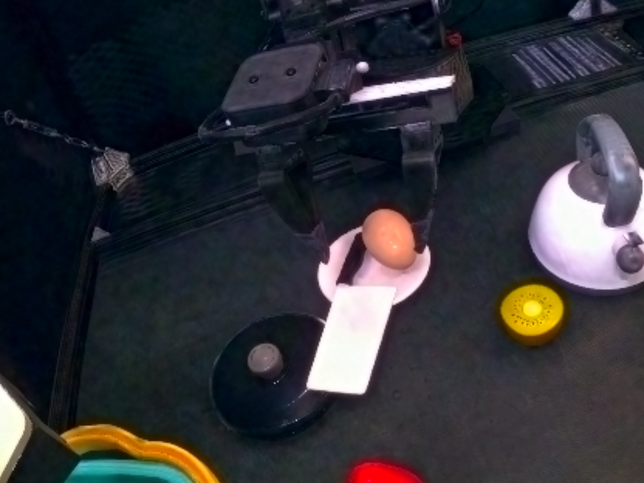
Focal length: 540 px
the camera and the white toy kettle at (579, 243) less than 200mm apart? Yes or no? no
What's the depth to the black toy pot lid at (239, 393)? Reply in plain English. Close to 409mm.
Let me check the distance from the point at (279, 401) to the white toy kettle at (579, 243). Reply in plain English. Close to 253mm.
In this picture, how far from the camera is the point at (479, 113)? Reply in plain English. Maybe 546mm.
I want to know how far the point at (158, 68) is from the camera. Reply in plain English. About 678mm from the camera.
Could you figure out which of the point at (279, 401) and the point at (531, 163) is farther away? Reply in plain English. Probably the point at (531, 163).
